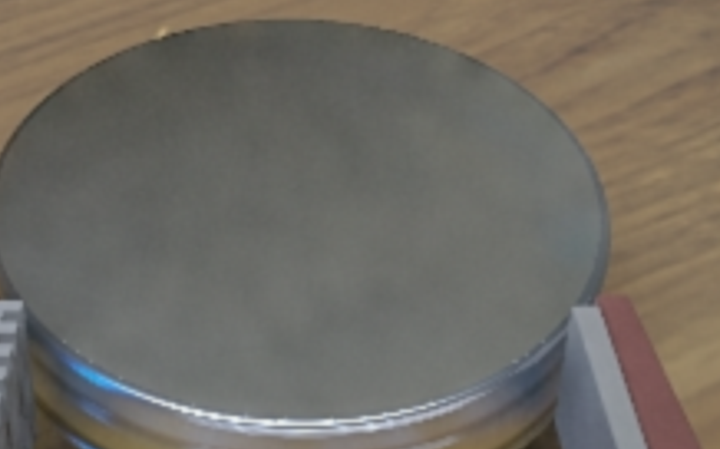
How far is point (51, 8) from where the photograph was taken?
262 millimetres

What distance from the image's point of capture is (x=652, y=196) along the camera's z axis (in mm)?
229

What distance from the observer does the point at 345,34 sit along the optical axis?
0.210m

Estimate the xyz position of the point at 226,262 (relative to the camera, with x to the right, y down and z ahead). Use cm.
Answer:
(-1.7, 0.5, 17.1)

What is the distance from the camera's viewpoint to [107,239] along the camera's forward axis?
17.3 cm

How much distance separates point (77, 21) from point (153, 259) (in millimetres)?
102

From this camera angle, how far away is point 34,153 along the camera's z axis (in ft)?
0.606

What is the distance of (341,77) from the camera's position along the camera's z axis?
7.93 inches

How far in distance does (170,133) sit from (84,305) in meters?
0.035

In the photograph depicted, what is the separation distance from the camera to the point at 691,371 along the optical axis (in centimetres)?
20.0

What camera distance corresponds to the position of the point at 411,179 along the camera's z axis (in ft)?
0.607

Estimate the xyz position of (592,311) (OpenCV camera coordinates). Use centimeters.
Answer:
(2.7, 1.0, 16.2)

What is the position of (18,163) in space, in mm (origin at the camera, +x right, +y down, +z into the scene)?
(-46, -8, 183)

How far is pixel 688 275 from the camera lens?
8.46 inches
